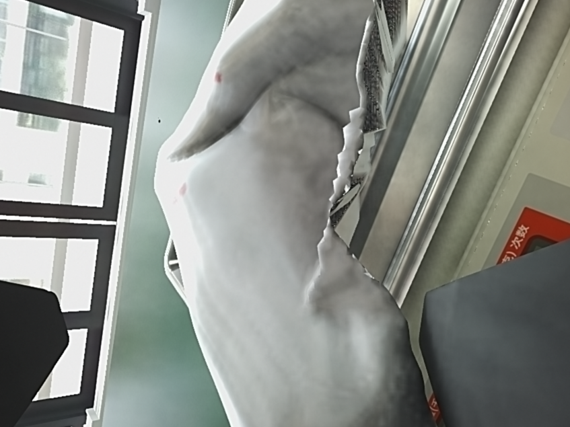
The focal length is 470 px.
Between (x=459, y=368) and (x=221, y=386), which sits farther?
(x=221, y=386)

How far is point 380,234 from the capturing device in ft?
0.775

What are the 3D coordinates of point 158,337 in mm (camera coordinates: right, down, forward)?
(-173, 171, 649)

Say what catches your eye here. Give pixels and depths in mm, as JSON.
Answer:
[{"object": "small white package", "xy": [235, 236], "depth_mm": 152}]

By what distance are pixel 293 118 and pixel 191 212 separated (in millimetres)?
57

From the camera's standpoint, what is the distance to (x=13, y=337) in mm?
72

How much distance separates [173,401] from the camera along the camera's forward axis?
23.67 inches

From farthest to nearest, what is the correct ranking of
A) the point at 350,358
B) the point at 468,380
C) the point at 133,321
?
the point at 133,321, the point at 350,358, the point at 468,380

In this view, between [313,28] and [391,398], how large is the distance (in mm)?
142

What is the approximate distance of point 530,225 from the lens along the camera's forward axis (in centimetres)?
18.2

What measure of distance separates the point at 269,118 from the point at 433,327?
0.141 m

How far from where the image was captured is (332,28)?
6.91 inches

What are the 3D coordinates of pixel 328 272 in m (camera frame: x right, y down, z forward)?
(0.009, 0.012, 0.095)

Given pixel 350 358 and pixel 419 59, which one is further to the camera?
pixel 419 59

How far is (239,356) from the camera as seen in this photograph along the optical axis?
0.345ft

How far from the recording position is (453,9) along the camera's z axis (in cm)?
20.9

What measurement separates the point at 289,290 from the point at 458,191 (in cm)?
13.2

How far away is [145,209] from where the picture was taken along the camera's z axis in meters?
0.713
